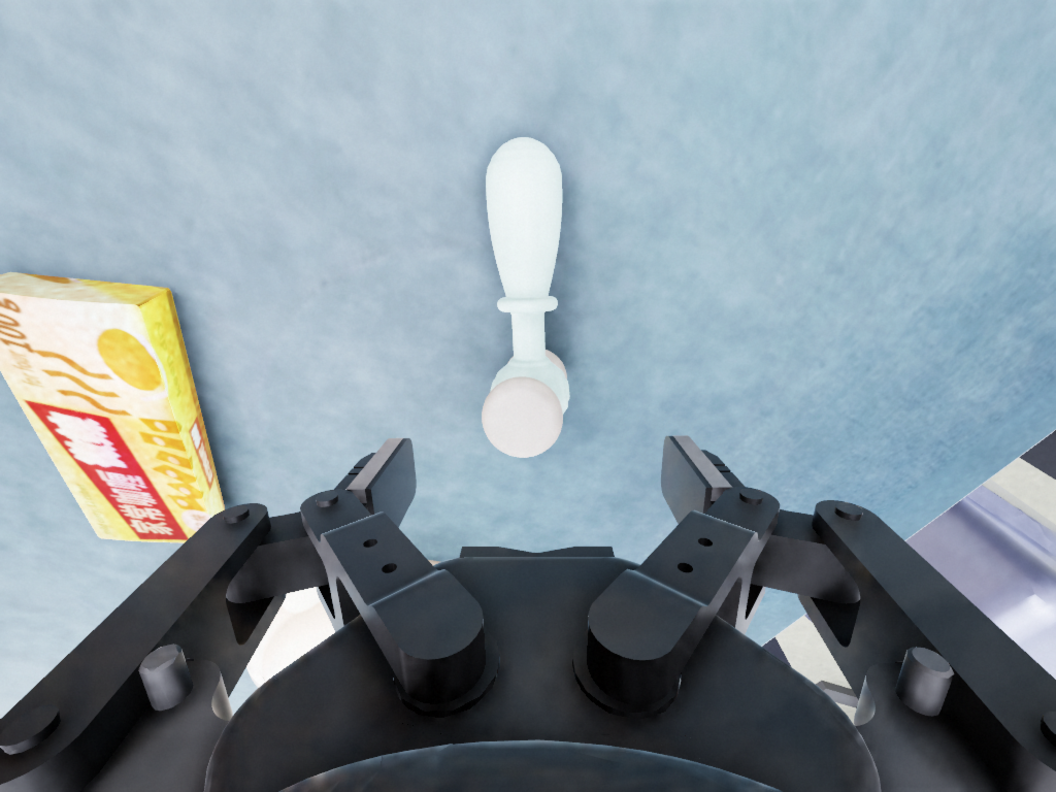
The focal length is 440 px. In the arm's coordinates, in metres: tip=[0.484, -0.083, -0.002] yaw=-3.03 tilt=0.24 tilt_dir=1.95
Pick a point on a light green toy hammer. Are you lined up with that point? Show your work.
Light green toy hammer: at (533, 184)
Going straight down, the gripper lands at: (533, 422)
Error right in the picture ≈ 0.004 m
Error up in the picture ≈ 0.081 m
Picture right, in the arm's axes = (cos(yaw), sin(yaw)) = (cos(-3.03), sin(-3.03)) = (-0.994, -0.111)
Picture up, in the arm's axes = (-sin(yaw), cos(yaw)) = (0.111, -0.994)
Move = error right × picture right + error up × picture up = 0.004 × (-0.994, -0.111) + 0.081 × (0.111, -0.994) = (0.005, -0.081) m
New position = tip + move = (0.484, -0.083) + (0.005, -0.081) = (0.489, -0.164) m
Length of the move = √(0.005² + (-0.081)²) = 0.081 m
Lined up (within 0.02 m)? 0.081 ≥ 0.02, so no
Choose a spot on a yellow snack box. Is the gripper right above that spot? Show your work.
Yellow snack box: at (95, 342)
Going straight down, the gripper lands at: (533, 422)
Error right in the picture ≈ -0.195 m
Error up in the picture ≈ 0.023 m
Picture right, in the arm's axes = (cos(yaw), sin(yaw)) = (cos(-3.03), sin(-3.03)) = (-0.994, -0.111)
Picture up, in the arm's axes = (-sin(yaw), cos(yaw)) = (0.111, -0.994)
Move = error right × picture right + error up × picture up = -0.195 × (-0.994, -0.111) + 0.023 × (0.111, -0.994) = (0.196, -0.001) m
New position = tip + move = (0.484, -0.083) + (0.196, -0.001) = (0.680, -0.084) m
Length of the move = √(0.196² + (-0.001)²) = 0.196 m
Lined up (within 0.02 m)? 0.196 ≥ 0.02, so no
